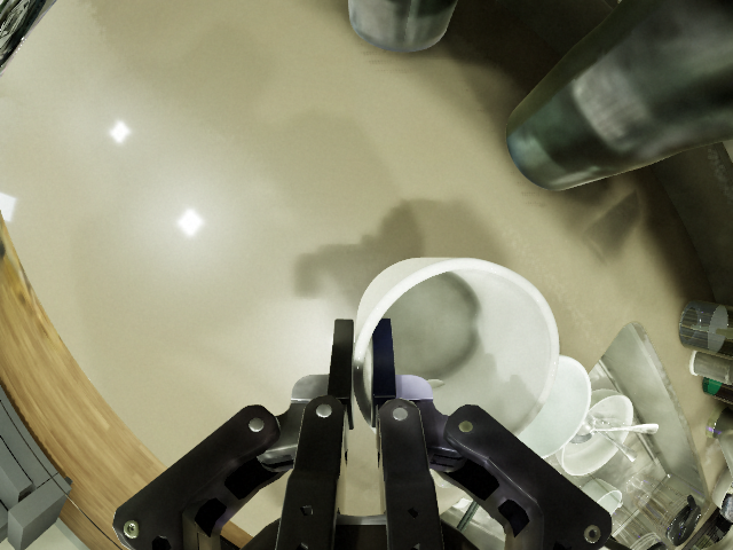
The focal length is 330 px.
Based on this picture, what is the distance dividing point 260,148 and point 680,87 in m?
0.294

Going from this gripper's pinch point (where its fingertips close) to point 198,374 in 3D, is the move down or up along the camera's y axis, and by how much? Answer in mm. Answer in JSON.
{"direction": "down", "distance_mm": 68}

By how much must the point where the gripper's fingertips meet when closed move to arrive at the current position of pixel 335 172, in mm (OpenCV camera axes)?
(-25, -110, 132)

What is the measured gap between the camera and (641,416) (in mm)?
455

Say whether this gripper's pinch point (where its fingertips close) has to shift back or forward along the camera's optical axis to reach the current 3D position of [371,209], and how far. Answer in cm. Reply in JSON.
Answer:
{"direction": "forward", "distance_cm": 13.3}

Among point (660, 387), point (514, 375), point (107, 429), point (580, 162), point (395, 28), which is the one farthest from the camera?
point (107, 429)

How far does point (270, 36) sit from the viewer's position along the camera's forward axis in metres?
0.253

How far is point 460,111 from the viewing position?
0.259 metres

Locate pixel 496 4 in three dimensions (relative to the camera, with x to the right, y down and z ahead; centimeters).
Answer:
(14.4, -30.0, 25.3)

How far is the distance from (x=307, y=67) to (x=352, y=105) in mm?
61

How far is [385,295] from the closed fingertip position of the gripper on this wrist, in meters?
0.029

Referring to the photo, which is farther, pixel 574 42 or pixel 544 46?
pixel 544 46

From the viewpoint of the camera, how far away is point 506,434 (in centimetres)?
7.6

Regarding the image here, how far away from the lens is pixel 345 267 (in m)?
0.264

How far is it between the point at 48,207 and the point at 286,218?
12.79 inches

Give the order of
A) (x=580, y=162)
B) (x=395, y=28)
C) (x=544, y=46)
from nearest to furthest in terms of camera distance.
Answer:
1. (x=580, y=162)
2. (x=395, y=28)
3. (x=544, y=46)

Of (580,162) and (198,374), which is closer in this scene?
(580,162)

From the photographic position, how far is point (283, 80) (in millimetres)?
256

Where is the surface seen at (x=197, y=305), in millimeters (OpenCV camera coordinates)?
(-151, 27, 264)

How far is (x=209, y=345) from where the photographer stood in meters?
0.266

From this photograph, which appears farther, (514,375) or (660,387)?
(660,387)

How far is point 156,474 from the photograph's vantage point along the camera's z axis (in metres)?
1.216

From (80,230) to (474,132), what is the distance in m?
0.418

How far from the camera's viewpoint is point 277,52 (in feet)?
0.834

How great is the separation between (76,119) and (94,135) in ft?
0.184

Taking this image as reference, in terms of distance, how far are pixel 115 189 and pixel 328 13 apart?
0.924ft

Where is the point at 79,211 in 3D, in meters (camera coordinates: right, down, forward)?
(-0.319, -0.071, 0.258)
